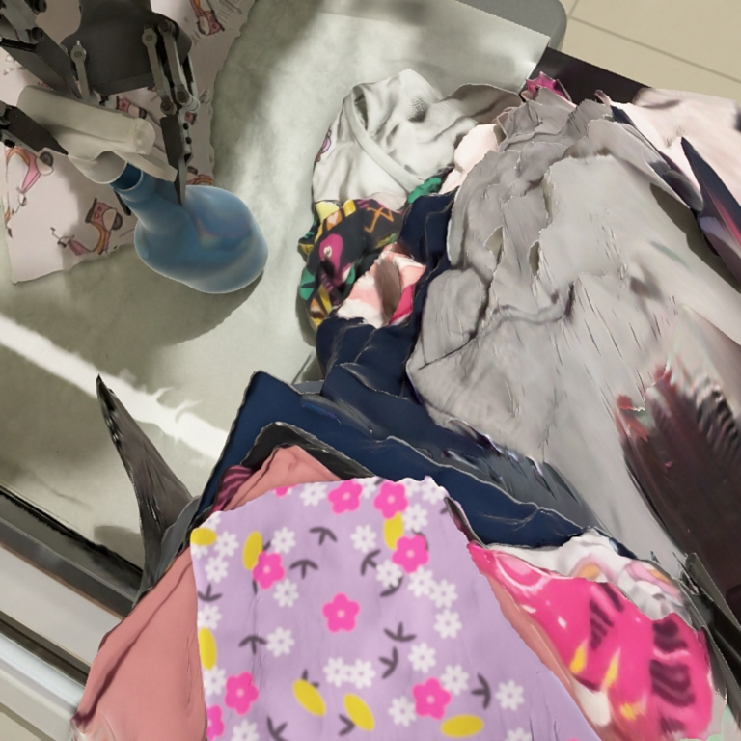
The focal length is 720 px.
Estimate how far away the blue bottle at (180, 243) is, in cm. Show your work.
Actual size ≈ 7.9 cm
Edge pixels: (171, 278), (198, 185)
Size in the image = √((198 - 171)² + (278 - 185)²) = 97 px
Depth = focal length × actual size / size in the image = 720 × 7.9 / 97 = 58.6 cm
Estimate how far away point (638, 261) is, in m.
0.459
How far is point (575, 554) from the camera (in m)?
0.409
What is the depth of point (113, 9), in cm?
49.0
